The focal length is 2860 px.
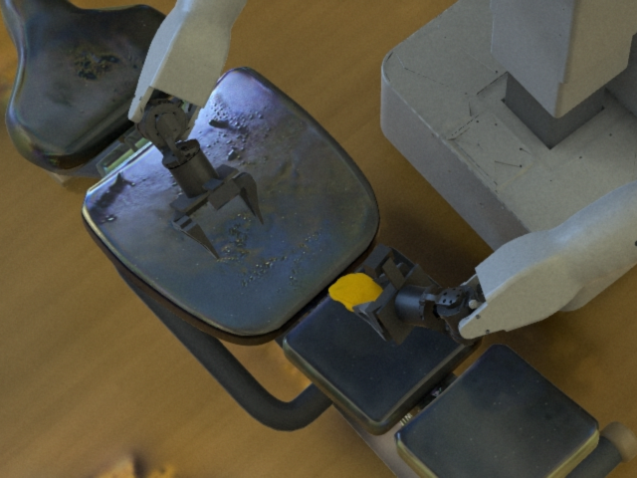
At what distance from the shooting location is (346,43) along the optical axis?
16.565 feet

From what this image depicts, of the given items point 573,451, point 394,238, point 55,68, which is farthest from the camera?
point 394,238

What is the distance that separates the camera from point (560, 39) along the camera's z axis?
4.32 metres

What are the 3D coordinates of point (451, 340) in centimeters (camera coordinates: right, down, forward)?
(19.9, 15.2, 428.8)

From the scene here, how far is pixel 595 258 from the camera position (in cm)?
399.3

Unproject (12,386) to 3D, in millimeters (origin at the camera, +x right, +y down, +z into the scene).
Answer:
(-509, 246, 4763)

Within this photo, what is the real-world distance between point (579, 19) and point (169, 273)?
2.392 feet

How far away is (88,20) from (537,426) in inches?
39.04

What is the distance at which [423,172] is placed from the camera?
4852 millimetres

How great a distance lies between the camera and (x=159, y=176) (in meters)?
4.43

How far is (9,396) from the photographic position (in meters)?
4.75

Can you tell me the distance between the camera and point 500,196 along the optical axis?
182.50 inches

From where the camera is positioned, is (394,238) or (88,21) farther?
(394,238)

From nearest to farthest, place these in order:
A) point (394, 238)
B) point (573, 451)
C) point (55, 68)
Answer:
point (573, 451) → point (55, 68) → point (394, 238)

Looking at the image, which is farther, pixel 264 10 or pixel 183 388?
pixel 264 10

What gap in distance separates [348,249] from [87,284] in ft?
2.12

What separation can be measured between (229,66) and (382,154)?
0.32 m

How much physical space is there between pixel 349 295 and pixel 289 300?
0.14 m

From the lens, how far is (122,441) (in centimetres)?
471.7

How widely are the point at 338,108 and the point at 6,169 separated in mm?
587

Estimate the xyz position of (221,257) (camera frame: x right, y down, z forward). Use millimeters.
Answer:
(-148, 28, 4365)

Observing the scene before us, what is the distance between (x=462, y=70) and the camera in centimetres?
474.1

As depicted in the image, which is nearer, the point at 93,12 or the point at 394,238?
the point at 93,12
